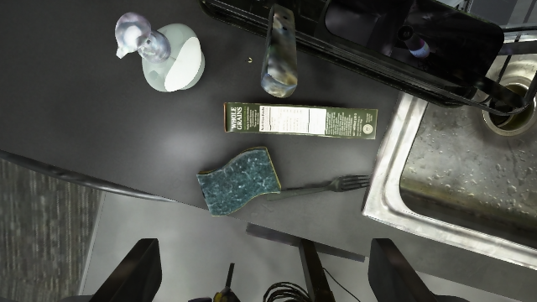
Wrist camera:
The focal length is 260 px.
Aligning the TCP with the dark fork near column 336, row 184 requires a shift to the right.
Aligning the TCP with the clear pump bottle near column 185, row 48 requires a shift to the left.
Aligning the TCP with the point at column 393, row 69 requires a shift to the right.
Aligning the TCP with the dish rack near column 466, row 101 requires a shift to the right.
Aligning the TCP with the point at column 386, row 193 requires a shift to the right.
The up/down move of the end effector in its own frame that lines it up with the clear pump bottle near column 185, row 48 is 10.8 cm up.
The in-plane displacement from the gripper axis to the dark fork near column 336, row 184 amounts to 10.6 cm right and 8.1 cm down.
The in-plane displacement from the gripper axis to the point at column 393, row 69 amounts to 12.6 cm right and 8.4 cm up.
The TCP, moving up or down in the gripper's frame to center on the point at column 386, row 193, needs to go 9.4 cm down.
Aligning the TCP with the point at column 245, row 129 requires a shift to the left.
